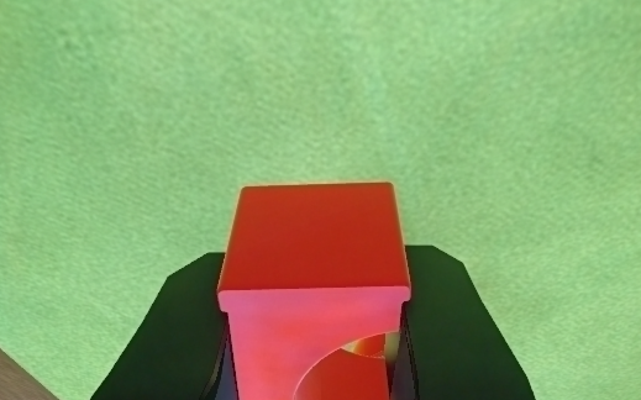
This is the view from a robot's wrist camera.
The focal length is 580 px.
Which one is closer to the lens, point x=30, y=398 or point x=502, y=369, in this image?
point x=502, y=369

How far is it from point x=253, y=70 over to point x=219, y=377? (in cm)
7.8

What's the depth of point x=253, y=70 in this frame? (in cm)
13.5

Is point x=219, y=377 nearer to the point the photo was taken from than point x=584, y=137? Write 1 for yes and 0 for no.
1

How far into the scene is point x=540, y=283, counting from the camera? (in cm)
18.0

